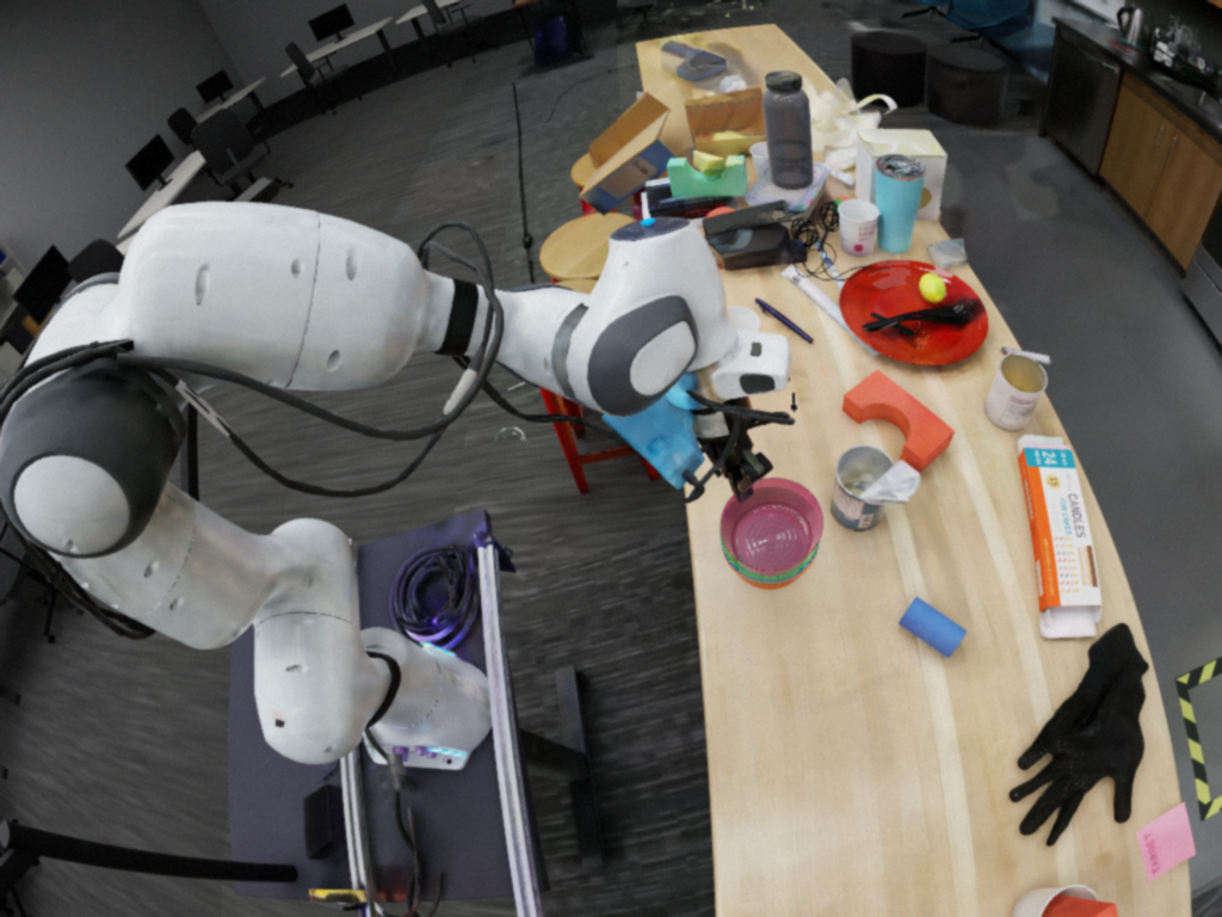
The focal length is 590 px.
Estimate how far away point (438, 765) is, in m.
0.723
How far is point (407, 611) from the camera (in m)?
0.852
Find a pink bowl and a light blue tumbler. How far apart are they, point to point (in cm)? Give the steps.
Pink bowl: at (740, 535), depth ~ 69.9 cm
Light blue tumbler: at (902, 192), depth ~ 85.6 cm
Difference in the image plane ~ 64.9 cm
Depth difference = 85.6 - 69.9 = 15.7 cm
Distance = sqrt(difference in the image plane**2 + depth difference**2) = sqrt(64.9**2 + 15.7**2) = 66.8 cm
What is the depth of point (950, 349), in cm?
81.6
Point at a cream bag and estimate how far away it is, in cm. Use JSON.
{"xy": [850, 111], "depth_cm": 122.8}
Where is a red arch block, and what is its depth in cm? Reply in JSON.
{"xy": [925, 434], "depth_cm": 72.0}
